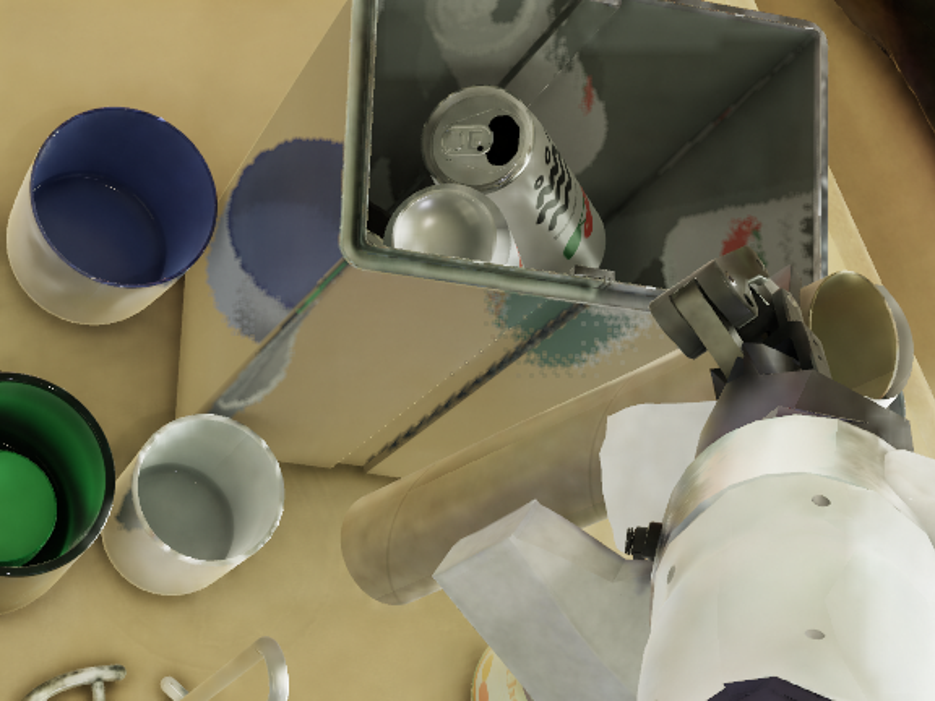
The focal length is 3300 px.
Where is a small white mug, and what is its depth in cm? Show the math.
Position in the image: (219, 484)
Edge pixels: (122, 575), (260, 438)
Size in pixels = sqrt((260 - 122)^2 + (575 - 438)^2) = 194 px
Actual size ≈ 10.2 cm
Distance = focal length * actual size / size in pixels = 3300 * 10.2 / 194 = 173.5 cm
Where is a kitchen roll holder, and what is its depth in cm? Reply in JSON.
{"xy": [276, 659], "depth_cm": 136.2}
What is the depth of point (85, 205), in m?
1.716
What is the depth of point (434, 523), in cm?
127.2
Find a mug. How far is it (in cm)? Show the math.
Position in the image: (125, 198)
Edge pixels: (27, 293), (184, 136)
Size in pixels = sqrt((184 - 27)^2 + (293 - 136)^2) = 222 px
Actual size ≈ 11.4 cm
Distance = focal length * actual size / size in pixels = 3300 * 11.4 / 222 = 169.5 cm
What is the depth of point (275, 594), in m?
1.698
